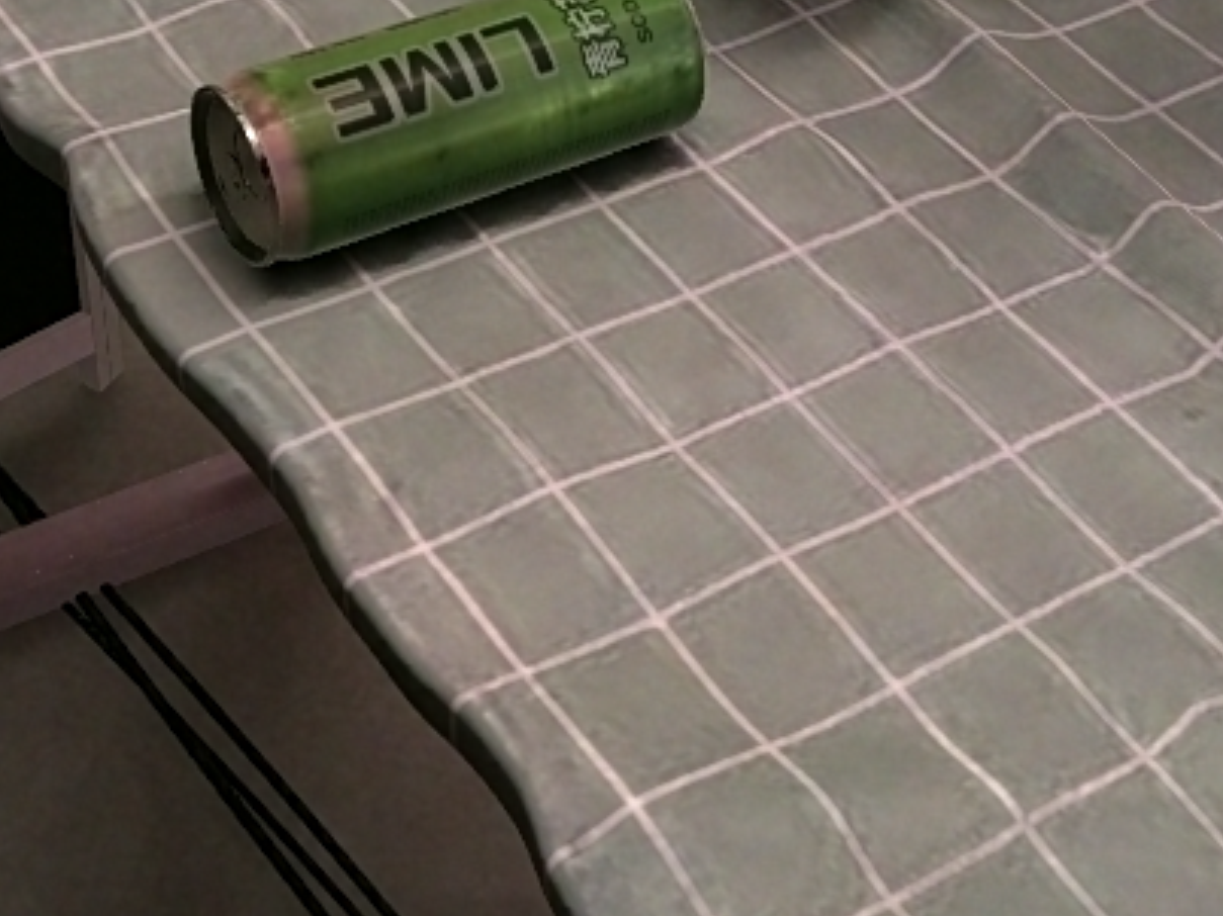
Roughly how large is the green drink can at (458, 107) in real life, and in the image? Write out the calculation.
True size ~ 15.1 cm
Endpoints: (203, 183), (703, 35)
Size in pixels = sqrt((703 - 203)**2 + (183 - 35)**2) = 521 px
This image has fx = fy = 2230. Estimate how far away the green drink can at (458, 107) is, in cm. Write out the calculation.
Depth = focal length * true size / size in pixels = 2230 * 15.1 / 521 = 64.6 cm
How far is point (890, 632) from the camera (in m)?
0.552
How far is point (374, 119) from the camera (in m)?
0.611
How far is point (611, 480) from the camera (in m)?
0.582
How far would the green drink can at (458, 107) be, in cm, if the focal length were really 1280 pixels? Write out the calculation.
Depth = focal length * true size / size in pixels = 1280 * 15.1 / 521 = 37.1 cm
